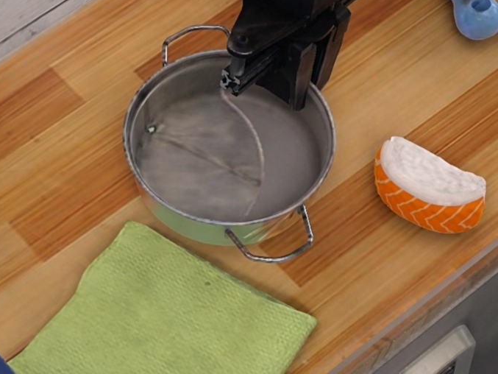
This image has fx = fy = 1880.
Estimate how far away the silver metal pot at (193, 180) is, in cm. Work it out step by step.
True span ≈ 9.8 cm
Edges: (135, 93), (316, 193)
Apparent span = √((316 − 135)² + (193 − 93)²) = 207 px
Depth = focal length × true span / apparent span = 1880 × 9.8 / 207 = 89.0 cm
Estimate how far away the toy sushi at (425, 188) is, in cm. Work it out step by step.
True span ≈ 5.6 cm
Edges: (374, 163), (480, 216)
Apparent span = √((480 − 374)² + (216 − 163)²) = 119 px
Depth = focal length × true span / apparent span = 1880 × 5.6 / 119 = 88.5 cm
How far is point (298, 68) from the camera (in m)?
0.844
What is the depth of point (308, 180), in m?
0.880
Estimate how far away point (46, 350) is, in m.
0.870
